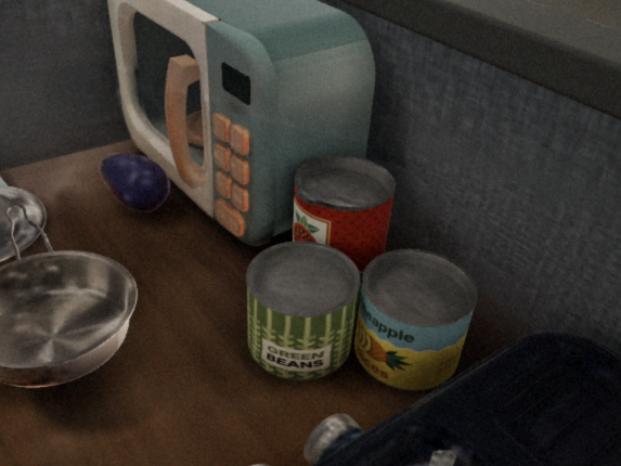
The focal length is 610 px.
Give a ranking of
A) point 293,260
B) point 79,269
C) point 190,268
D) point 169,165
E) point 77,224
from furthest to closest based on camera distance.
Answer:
point 169,165, point 77,224, point 190,268, point 79,269, point 293,260

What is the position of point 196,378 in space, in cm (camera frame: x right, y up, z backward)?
(-6.4, -8.2, -34.3)

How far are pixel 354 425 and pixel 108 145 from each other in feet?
1.233

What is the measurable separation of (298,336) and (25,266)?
18.2cm

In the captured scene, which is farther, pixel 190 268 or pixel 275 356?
pixel 190 268

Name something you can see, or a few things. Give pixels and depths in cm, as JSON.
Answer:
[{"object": "purple toy eggplant", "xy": [125, 172], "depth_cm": 44.4}, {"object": "silver metal saucepan", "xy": [55, 307], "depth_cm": 38.2}]

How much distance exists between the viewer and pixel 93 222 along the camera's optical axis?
0.456m

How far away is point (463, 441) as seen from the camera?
0.266 m

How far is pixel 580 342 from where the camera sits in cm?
31.8

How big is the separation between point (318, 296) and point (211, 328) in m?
0.078

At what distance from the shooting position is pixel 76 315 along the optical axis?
37.7 centimetres

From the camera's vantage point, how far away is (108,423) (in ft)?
1.040

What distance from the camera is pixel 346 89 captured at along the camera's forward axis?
0.390 metres

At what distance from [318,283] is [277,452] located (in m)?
0.094

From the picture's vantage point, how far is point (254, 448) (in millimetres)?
309

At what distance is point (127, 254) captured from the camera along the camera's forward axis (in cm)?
42.9

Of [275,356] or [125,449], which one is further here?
[275,356]

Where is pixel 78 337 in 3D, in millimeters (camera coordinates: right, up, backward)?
(-138, -62, -362)
